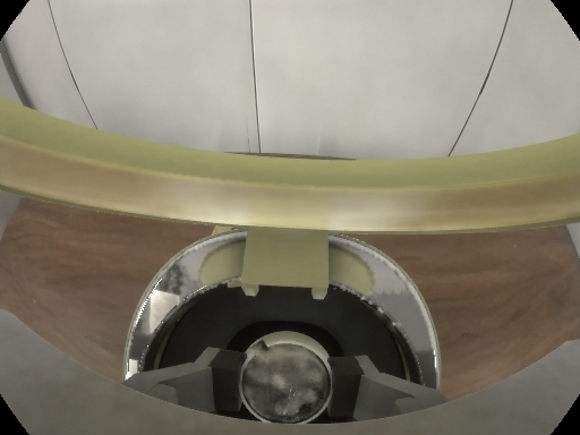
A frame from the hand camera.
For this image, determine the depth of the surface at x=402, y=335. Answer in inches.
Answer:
2.7 inches.
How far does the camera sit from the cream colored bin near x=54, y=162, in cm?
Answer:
1.1 centimetres.
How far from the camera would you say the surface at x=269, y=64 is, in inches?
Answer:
12.6 inches.
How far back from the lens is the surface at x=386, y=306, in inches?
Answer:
2.8 inches.
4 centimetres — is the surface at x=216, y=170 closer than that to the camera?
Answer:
Yes.
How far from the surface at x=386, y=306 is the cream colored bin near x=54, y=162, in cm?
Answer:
8.7 centimetres.
